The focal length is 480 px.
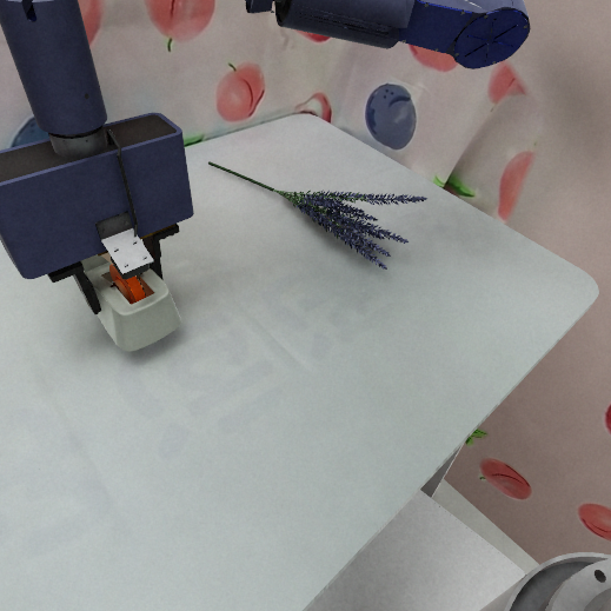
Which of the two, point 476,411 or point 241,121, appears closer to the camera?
point 476,411

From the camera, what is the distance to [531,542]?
103.9 centimetres

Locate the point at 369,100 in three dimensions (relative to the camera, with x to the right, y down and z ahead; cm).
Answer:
(10.9, -34.8, 79.0)

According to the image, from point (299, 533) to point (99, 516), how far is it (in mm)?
155

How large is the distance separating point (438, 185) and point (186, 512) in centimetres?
60.3

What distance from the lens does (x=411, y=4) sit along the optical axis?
34.1 centimetres

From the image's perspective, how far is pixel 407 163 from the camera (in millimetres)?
791

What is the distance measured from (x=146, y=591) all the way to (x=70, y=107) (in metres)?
0.337

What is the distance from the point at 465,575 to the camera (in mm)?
748

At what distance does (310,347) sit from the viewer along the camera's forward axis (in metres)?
0.504

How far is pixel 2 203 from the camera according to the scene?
0.332m

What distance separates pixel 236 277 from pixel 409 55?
42.9 centimetres

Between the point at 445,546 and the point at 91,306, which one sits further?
the point at 445,546

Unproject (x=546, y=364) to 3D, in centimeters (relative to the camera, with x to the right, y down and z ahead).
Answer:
(40.5, 9.8, 77.9)

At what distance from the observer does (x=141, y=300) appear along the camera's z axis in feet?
1.432

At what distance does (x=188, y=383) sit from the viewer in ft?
1.533

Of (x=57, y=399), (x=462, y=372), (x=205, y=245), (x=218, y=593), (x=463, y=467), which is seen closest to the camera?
(x=218, y=593)

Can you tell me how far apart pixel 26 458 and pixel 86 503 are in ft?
0.227

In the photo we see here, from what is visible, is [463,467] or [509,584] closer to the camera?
[509,584]

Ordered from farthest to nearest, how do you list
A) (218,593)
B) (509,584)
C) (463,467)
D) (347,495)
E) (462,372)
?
(463,467) → (509,584) → (462,372) → (347,495) → (218,593)

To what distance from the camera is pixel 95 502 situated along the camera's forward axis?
0.388 m

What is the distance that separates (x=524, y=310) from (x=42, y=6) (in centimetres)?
53.3

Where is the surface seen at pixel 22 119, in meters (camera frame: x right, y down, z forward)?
(-0.342, -0.227, 0.589)
